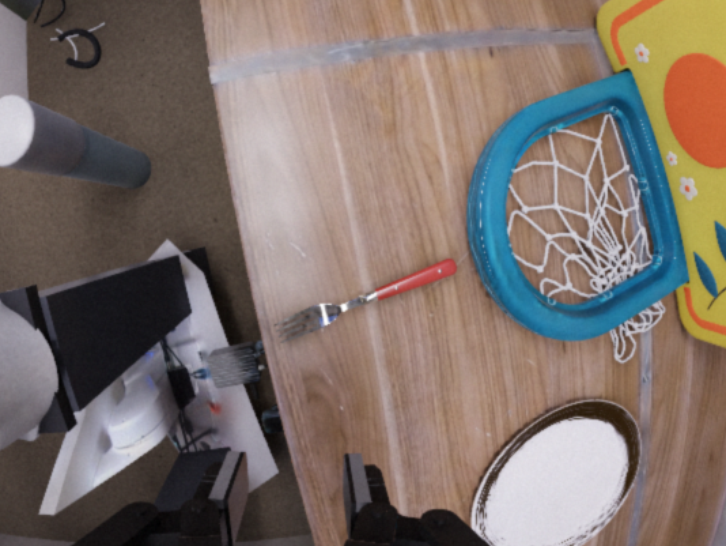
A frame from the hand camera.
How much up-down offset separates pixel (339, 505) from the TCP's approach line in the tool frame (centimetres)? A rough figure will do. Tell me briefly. 23 cm down relative to the gripper axis.
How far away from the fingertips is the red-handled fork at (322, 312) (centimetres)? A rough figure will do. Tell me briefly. I'd put it at 29 cm.
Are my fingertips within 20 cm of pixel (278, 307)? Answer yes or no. No
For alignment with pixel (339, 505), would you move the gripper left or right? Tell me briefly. The answer is right.
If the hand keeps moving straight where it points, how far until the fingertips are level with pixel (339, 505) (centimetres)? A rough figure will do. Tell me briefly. 29 cm or so.
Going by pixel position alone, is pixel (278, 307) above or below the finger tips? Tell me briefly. Pixel (278, 307) appears above the finger tips in the picture.
